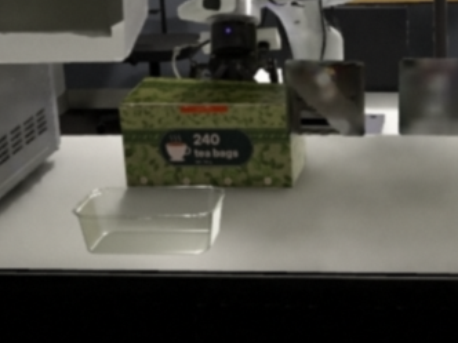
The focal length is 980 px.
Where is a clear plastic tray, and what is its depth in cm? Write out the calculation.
Position in the image: (142, 225)
Edge pixels: (78, 220), (219, 220)
Size in the image = 219 - 78 = 141 px
Actual size ≈ 16.8 cm
Distance from the camera = focal length * actual size / size in the image = 980 * 16.8 / 141 = 116.8 cm
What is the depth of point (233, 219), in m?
1.302
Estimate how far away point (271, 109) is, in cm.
139.0
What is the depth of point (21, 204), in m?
1.394
